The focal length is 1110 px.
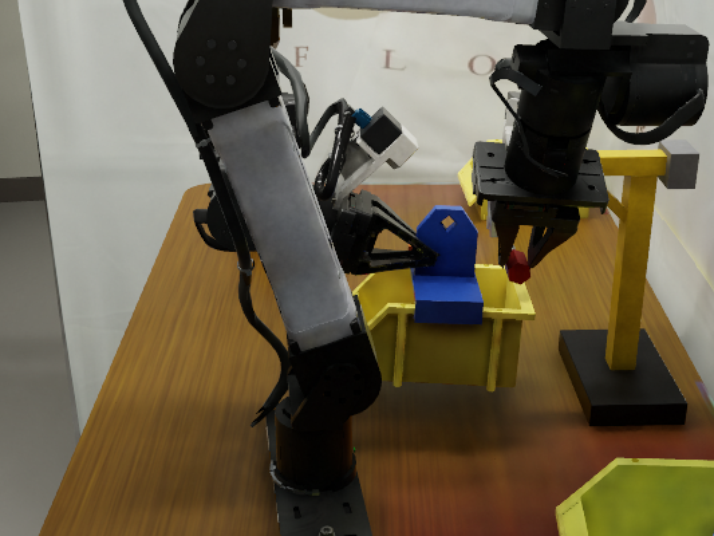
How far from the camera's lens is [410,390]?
43.01 inches

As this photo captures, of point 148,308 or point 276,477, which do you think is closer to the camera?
point 276,477

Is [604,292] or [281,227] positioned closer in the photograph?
[281,227]

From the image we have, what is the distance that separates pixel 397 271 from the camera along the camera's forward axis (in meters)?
1.083

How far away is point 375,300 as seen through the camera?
3.588 feet

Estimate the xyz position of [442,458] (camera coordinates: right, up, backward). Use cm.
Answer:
(7.6, -17.0, -98.5)

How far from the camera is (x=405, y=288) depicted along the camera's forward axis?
3.574ft

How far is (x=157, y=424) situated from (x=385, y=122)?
35.4cm

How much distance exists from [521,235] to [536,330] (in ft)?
0.883

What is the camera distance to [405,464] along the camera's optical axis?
38.48 inches

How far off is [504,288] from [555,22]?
388mm

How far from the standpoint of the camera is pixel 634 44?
0.773 m

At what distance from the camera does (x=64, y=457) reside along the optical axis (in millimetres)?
2287

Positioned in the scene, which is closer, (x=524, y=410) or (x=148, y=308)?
(x=524, y=410)

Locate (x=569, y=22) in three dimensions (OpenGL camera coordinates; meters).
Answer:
(0.144, 0.166, -0.746)

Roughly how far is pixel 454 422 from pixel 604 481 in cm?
22.1

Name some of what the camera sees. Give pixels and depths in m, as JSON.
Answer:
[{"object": "blue bracket", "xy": [441, 294], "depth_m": 0.987}, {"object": "yellow stand", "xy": [611, 361], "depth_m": 1.075}]

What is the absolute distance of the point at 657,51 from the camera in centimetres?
78.4
